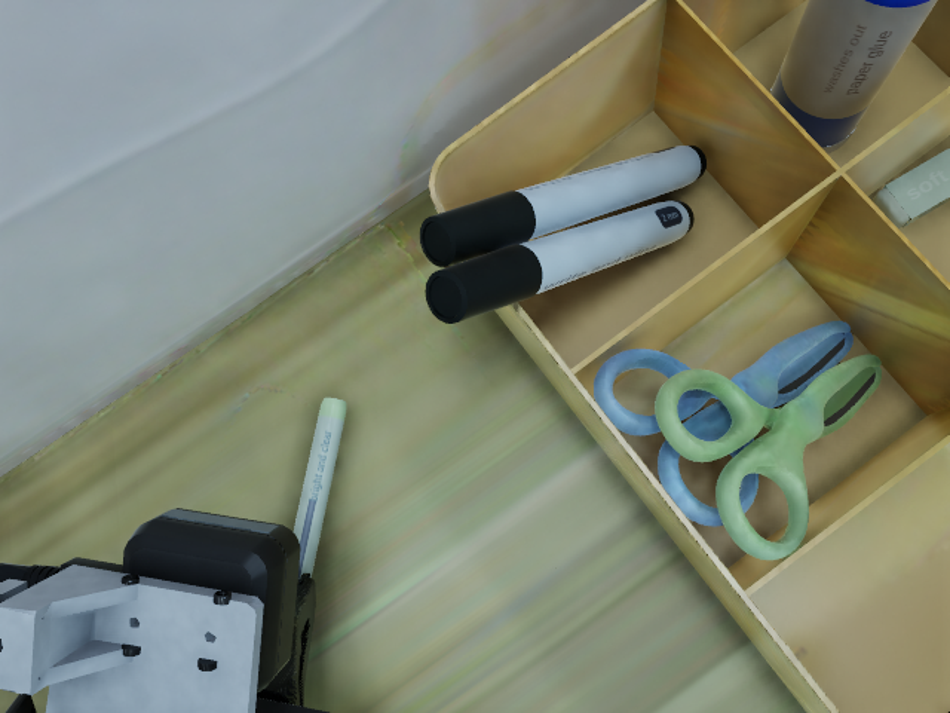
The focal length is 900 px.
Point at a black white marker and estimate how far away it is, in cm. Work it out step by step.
Position in the image: (665, 217)
Edge pixels: (603, 220), (618, 262)
Size in the image = √((618 − 603)² + (262 − 220)²) = 45 px
True size ≈ 1.6 cm
Distance = focal length × true size ÷ size in the image = 900 × 1.6 ÷ 45 = 32.0 cm
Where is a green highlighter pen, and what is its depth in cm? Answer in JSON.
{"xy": [330, 427], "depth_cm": 35.2}
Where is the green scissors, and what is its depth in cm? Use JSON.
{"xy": [851, 379], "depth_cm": 32.3}
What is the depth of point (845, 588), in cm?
32.7
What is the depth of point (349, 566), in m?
0.350
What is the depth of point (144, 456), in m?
0.368
